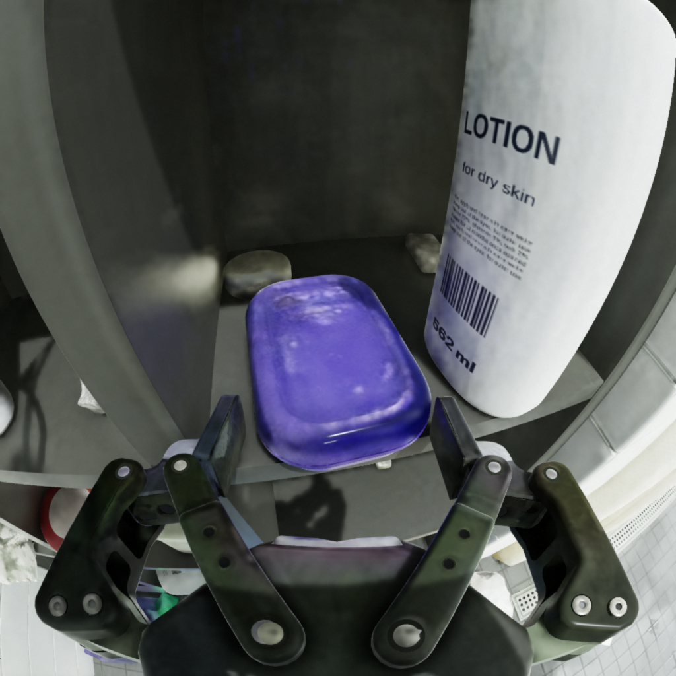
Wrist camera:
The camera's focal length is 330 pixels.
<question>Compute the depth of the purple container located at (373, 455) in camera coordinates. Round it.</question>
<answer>About 12 centimetres.</answer>
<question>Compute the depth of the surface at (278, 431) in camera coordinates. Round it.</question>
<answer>About 11 centimetres.</answer>
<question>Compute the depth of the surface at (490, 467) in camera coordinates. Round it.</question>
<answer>About 9 centimetres.</answer>
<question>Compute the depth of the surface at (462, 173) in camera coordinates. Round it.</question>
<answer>About 11 centimetres.</answer>
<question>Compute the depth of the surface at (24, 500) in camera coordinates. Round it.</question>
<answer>About 19 centimetres.</answer>
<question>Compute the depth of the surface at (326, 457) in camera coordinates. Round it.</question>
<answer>About 11 centimetres.</answer>
